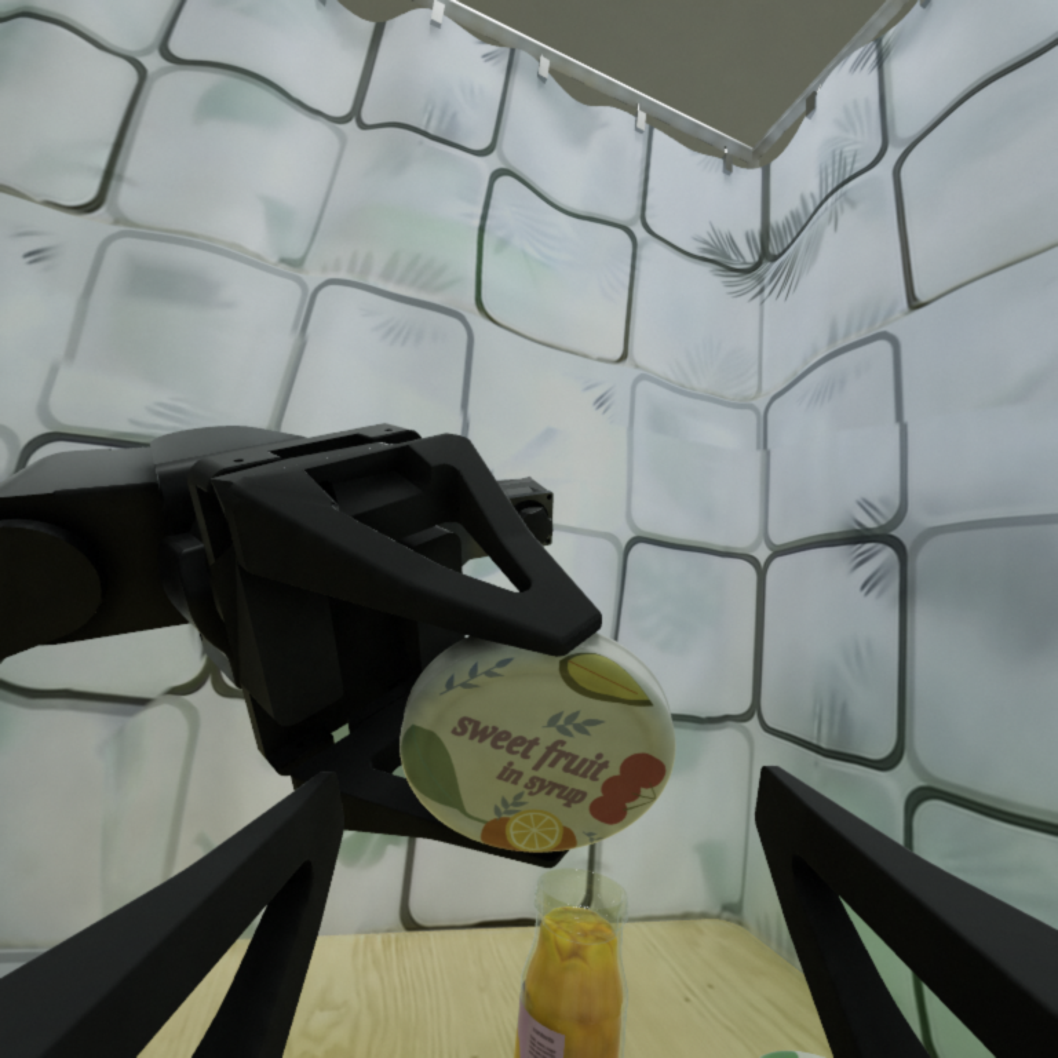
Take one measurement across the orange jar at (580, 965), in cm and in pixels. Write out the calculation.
True size: about 5.5 cm
Endpoints: (526, 961), (623, 969)
Size in the image = sqrt((623 - 526)^2 + (969 - 961)^2) = 97 px
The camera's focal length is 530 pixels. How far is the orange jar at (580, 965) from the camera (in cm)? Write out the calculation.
Distance = focal length * true size / size in the image = 530 * 5.5 / 97 = 30.1 cm
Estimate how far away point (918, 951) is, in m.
0.062
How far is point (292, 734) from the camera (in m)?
0.174
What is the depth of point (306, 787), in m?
0.095
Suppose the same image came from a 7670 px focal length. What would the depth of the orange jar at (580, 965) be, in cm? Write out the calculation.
Distance = focal length * true size / size in the image = 7670 * 5.5 / 97 = 434.9 cm
